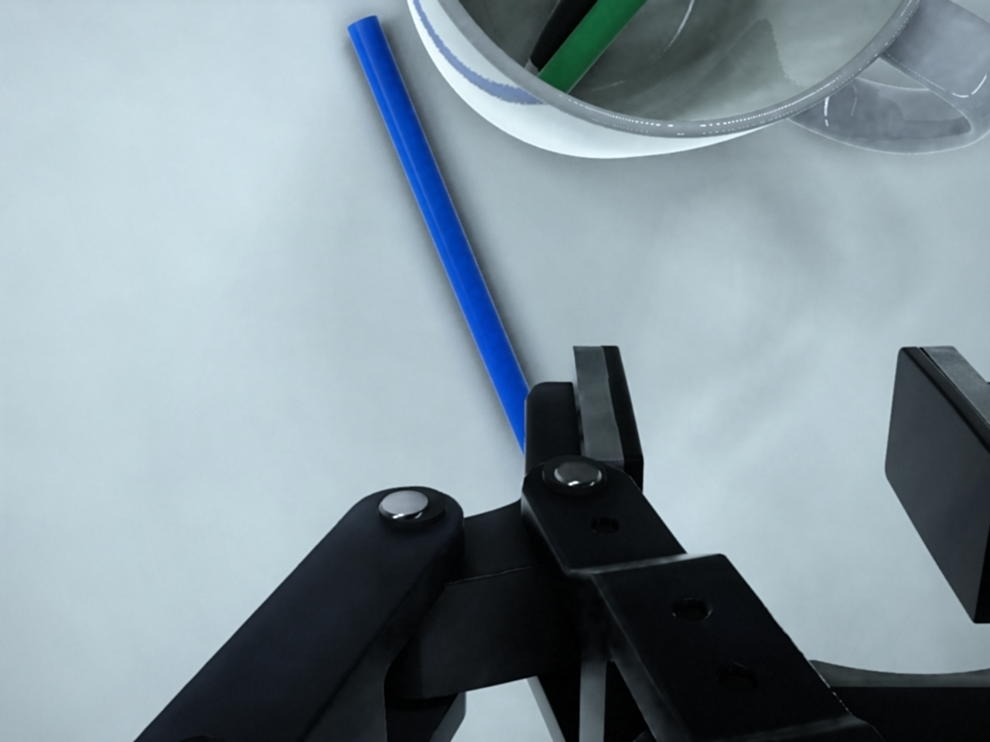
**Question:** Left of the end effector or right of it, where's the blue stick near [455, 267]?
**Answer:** left

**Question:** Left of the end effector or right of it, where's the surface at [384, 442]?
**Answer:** left

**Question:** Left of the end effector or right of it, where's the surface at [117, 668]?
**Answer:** left

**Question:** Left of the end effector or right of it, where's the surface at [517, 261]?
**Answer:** left

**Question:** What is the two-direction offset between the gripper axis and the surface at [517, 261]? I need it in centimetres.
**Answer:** 3.4 left / 1.5 down

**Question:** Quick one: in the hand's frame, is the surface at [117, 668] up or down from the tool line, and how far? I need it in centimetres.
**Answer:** 10.6 down

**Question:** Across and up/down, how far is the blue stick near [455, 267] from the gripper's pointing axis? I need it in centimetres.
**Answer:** 4.9 left / 1.4 down

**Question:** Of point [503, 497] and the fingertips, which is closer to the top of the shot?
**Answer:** the fingertips

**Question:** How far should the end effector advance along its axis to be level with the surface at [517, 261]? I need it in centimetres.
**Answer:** 11.4

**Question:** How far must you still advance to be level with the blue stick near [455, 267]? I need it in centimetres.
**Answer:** 10.5

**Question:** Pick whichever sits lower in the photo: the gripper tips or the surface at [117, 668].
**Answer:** the surface at [117, 668]

